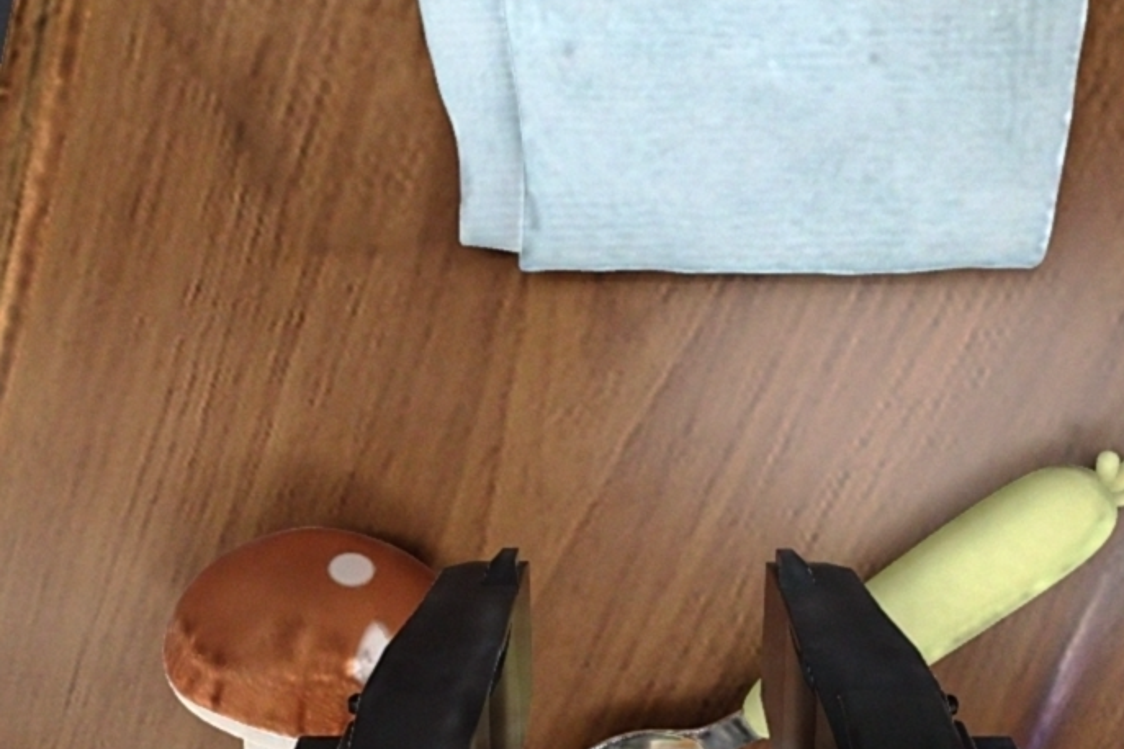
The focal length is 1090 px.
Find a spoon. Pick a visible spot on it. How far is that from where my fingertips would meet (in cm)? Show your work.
Where the fingertips would meet: at (646, 627), depth ≈ 16.5 cm
Spoon: at (920, 592), depth ≈ 22.4 cm
Forward = object depth - fingertip depth = 22.4 - 16.5 = 5.9 cm
Right of the fingertips ≈ 5.7 cm
Down from the fingertips ≈ 1.0 cm
Distance = √(forward² + right² + down²) = √(5.9² + 5.7² + 1.0²) = 8.3 cm
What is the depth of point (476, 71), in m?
0.201
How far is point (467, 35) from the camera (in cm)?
20.0
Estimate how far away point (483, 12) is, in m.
0.199
